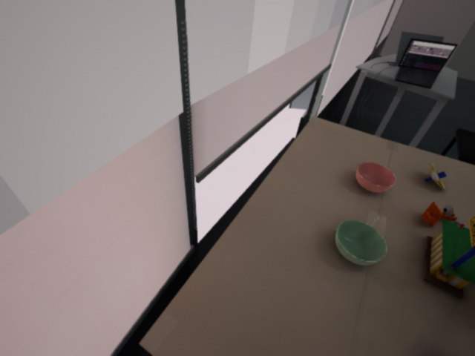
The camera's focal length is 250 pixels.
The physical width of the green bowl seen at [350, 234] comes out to 13.6 cm.
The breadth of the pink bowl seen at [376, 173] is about 13.5 cm.
